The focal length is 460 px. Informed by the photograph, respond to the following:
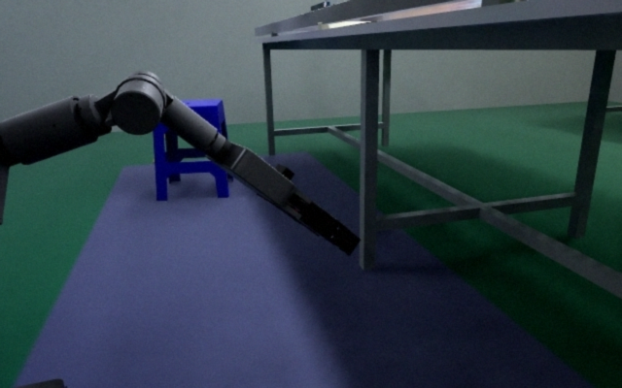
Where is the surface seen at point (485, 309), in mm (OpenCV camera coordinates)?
(476, 317, 1257)

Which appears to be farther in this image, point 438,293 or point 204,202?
point 204,202

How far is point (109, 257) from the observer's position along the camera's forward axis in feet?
5.37

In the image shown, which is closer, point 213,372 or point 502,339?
point 213,372

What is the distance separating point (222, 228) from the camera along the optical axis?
6.148 feet

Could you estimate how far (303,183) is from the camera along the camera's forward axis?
245.4 cm

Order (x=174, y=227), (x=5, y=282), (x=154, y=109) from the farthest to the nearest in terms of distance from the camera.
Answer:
(x=174, y=227) → (x=5, y=282) → (x=154, y=109)

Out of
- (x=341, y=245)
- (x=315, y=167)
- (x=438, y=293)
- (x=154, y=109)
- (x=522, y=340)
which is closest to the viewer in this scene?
(x=154, y=109)

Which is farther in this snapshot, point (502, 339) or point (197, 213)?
point (197, 213)

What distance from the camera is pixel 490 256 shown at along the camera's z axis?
5.147 feet

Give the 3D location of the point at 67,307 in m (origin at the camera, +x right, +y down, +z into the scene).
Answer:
(-0.700, 0.326, 1.325)

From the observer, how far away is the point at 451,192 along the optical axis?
67.38 inches

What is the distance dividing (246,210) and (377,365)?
1165 mm

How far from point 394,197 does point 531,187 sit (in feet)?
2.32

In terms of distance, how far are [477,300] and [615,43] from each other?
0.91 meters

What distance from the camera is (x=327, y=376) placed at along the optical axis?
1.02 metres

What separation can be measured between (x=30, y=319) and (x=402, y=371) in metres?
1.01

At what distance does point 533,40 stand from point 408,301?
83.0cm

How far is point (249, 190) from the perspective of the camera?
2.36 meters

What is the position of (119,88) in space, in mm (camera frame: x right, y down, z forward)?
(-278, -153, 666)

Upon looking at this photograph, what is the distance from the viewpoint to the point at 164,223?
1.94m

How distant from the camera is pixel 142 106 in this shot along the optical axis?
63.6 cm

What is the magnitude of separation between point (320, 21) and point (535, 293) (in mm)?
1086
